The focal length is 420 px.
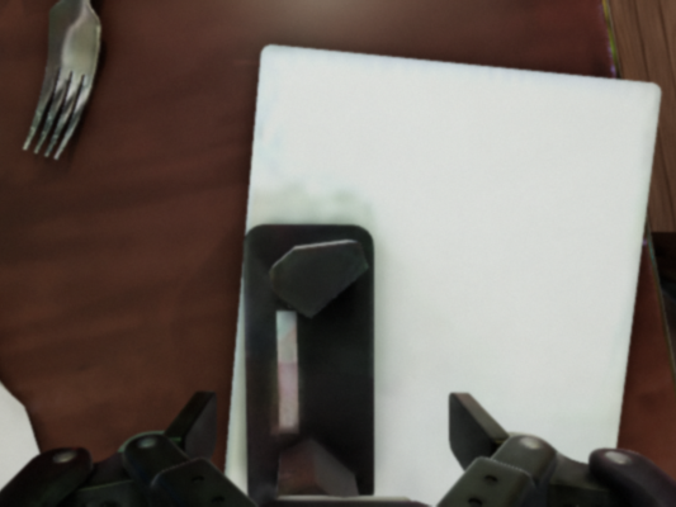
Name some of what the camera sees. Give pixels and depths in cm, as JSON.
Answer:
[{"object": "metal utensil", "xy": [80, 41], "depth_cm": 19.6}]

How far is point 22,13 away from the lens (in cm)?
20.0

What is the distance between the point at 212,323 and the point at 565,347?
0.181 meters

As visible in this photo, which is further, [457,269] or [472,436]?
[457,269]

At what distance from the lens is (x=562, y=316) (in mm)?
219

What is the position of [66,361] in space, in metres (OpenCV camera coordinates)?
(-0.141, 0.056, 0.209)

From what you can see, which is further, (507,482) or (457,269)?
(457,269)

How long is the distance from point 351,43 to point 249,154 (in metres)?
0.076

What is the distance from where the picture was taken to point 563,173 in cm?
21.6

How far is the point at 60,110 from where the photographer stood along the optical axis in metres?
0.203

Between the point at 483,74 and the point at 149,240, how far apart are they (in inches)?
7.39

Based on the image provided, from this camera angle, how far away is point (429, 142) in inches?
8.27

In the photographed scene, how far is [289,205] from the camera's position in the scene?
0.677ft

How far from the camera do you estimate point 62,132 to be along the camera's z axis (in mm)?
204

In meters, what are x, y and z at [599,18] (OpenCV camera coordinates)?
(0.133, -0.120, 0.221)

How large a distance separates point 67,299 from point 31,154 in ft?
0.251

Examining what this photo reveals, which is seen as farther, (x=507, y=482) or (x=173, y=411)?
(x=173, y=411)

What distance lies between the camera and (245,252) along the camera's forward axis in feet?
0.629
